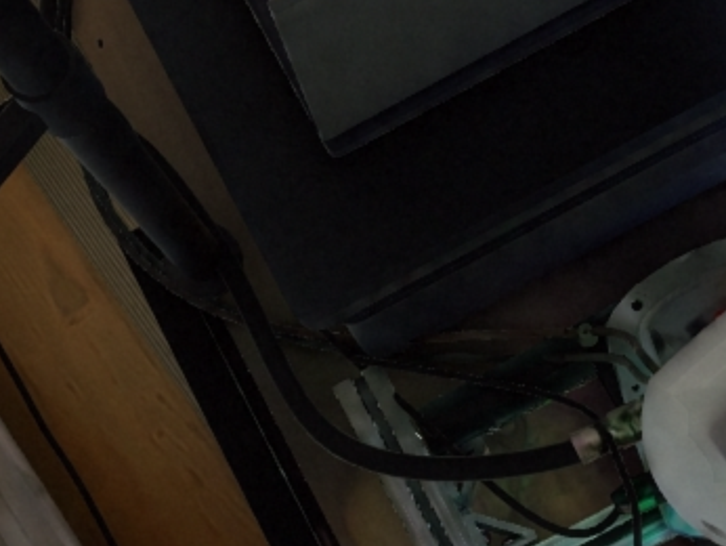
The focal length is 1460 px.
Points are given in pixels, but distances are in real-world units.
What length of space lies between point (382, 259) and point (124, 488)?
1.02 meters

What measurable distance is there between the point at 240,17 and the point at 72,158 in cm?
105.6

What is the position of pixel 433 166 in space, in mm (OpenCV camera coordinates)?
(43, -65, 902)

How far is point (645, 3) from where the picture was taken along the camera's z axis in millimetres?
913

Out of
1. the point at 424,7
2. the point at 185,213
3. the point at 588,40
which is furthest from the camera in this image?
the point at 185,213

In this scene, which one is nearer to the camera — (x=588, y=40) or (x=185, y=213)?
(x=588, y=40)

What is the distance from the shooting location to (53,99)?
75.7 cm

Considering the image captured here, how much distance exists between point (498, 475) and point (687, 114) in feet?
0.85

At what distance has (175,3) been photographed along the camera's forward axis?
0.96 meters

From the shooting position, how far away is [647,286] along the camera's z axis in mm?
994

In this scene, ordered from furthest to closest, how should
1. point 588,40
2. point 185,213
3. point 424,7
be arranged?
1. point 185,213
2. point 588,40
3. point 424,7

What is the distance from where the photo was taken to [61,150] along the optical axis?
6.440ft

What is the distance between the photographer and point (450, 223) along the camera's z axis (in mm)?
891

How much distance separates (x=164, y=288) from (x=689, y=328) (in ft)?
1.28

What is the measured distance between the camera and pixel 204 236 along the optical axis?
102.4 cm

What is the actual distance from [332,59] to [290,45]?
0.05 metres

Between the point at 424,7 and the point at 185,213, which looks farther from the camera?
the point at 185,213

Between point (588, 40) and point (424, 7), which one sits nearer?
point (424, 7)

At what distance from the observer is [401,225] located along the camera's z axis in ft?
2.93

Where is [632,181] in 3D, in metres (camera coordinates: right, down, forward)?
(0.173, -0.058, 0.948)

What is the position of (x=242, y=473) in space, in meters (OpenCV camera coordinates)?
(-0.086, 0.143, 1.038)

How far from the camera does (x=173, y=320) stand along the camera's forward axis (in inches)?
42.45

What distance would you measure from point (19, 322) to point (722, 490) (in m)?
1.44
